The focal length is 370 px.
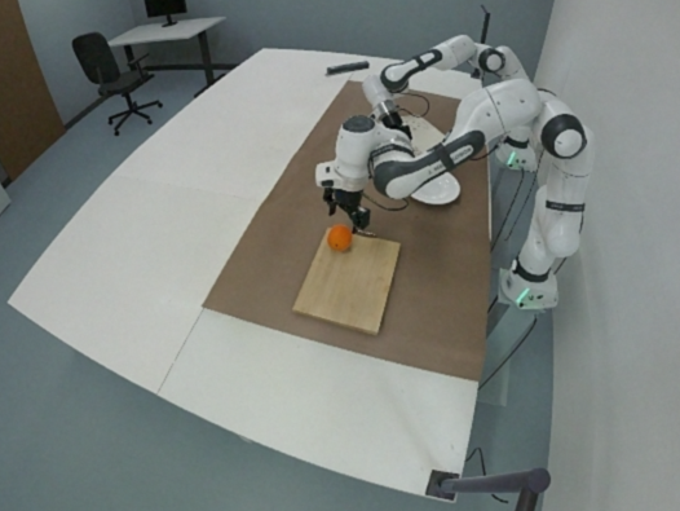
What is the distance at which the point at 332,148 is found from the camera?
1.50 meters

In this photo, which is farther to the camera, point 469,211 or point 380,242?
point 469,211

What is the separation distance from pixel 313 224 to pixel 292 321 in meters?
0.37

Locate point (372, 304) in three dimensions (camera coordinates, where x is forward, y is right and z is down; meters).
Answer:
(0.994, 0.090, 0.134)

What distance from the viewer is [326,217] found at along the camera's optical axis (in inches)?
48.44

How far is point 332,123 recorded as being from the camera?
1636 mm

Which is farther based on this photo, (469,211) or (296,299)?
(469,211)

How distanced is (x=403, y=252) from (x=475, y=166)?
1.985 feet

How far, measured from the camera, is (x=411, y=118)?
1679 mm

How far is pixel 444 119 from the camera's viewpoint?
1.69 metres

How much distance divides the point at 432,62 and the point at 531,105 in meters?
0.69

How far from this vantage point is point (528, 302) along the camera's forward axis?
3.719 feet

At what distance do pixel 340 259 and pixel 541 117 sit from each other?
67.9 centimetres

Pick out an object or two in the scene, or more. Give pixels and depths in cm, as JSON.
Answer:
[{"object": "light wooden cutting board", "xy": [360, 272], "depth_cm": 106.5}]

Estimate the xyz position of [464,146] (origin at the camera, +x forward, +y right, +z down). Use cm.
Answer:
(70.0, 25.5, -22.2)

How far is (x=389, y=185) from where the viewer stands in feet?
2.46

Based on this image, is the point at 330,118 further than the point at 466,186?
Yes

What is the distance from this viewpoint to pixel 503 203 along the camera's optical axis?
1.84 metres
